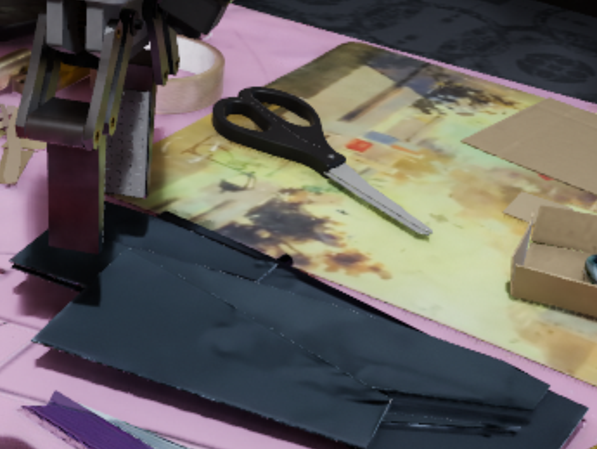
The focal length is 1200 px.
Input: I need to know if the spot at (87, 13) is closer than 0.8 meters to the camera. Answer yes or no.
Output: Yes.
Input: Has the dark card @ (390, 345) got more than 0.81 meters of space between it and the camera? Answer yes or no.
Output: No.
Input: From the viewpoint of this shot, is the spot at (56, 337) under 0.4 meters away? Answer yes or no.
Output: No.
Input: how much further is the spot at (362, 51) than the spot at (208, 347) from the cam
Output: 0.400 meters.
Input: How far do you reckon the dark card @ (390, 345) is from the spot at (56, 337)?
Output: 0.156 meters.
Input: Kindly provide the distance between the spot at (428, 439) and the spot at (87, 13).
Output: 0.231 meters.
Input: Range to the spot at (239, 163)?
Output: 0.760 meters.
Input: the depth at the spot at (428, 439)?
Output: 0.523 meters.
